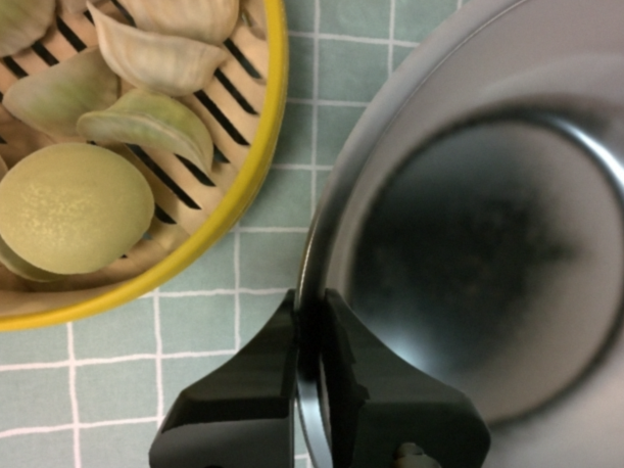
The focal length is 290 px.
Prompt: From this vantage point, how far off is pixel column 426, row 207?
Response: 17.4cm

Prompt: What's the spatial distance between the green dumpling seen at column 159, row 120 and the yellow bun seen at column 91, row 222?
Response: 4.8cm

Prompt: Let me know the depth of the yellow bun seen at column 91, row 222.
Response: 10.6cm

